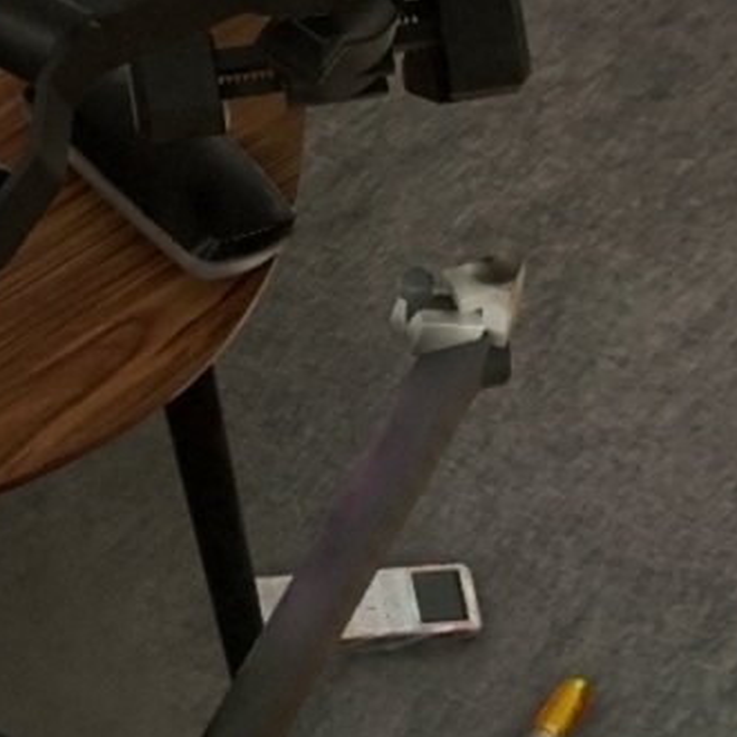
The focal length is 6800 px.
Distance of the surface at (x=356, y=112) from camera < 29 ft? Yes or no? Answer: Yes
How far away from the viewer does the surface at (x=206, y=628) sit? I need it in feet. Answer: 12.3 ft
Distance, the surface at (x=206, y=628) to the surface at (x=684, y=651)? I need it in feet. Answer: 0.9 ft
Is the surface at (x=110, y=329) less than 20 ft away from where the picture was taken? Yes or no? Answer: Yes
I wonder if the surface at (x=342, y=43) is further away from the camera than the surface at (x=686, y=735). Yes or no? Answer: No
How far is the surface at (x=702, y=14) from me, looking through this camera? I need it in feet. Answer: 13.7 ft
